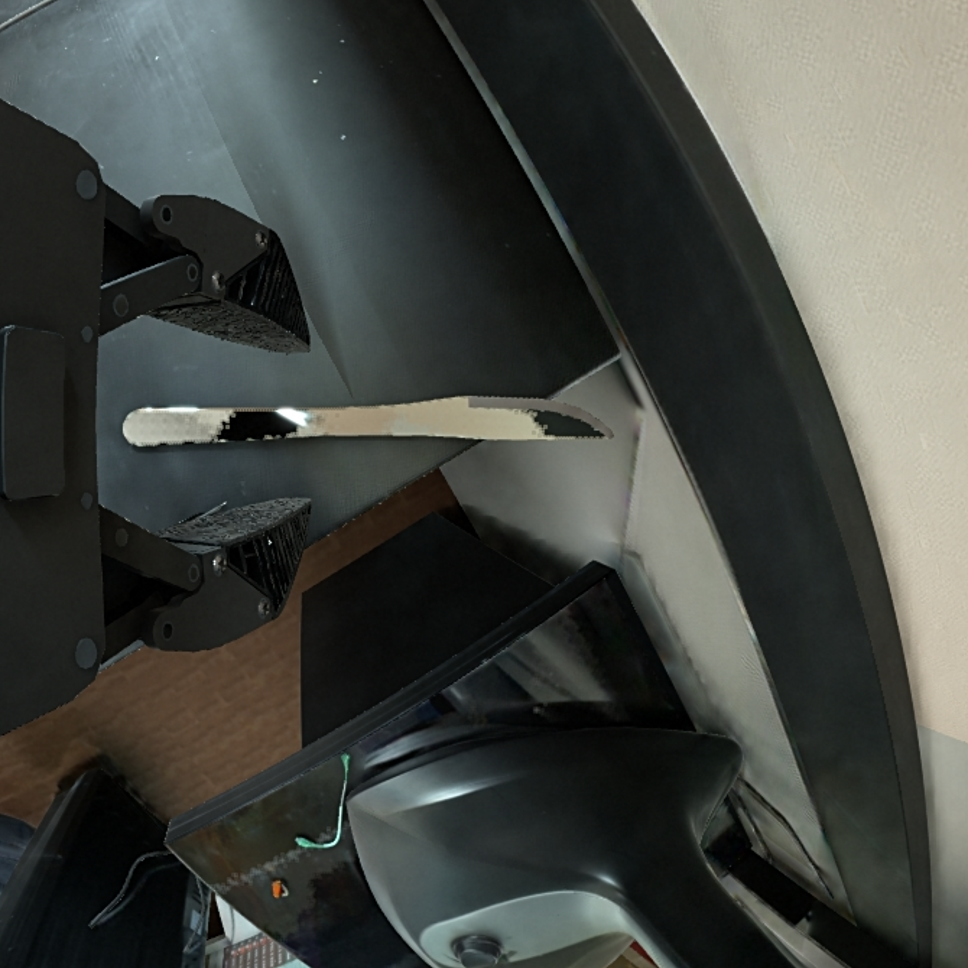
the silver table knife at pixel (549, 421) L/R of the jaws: right
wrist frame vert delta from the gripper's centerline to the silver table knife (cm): up 0.2
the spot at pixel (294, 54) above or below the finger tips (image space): above
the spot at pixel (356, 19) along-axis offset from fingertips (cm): 2.8
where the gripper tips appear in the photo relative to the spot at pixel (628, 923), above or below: above
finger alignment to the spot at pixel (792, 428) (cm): right 17.3; down 0.1
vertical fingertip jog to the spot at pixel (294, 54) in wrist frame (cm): up 16.8
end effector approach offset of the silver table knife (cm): 6.6
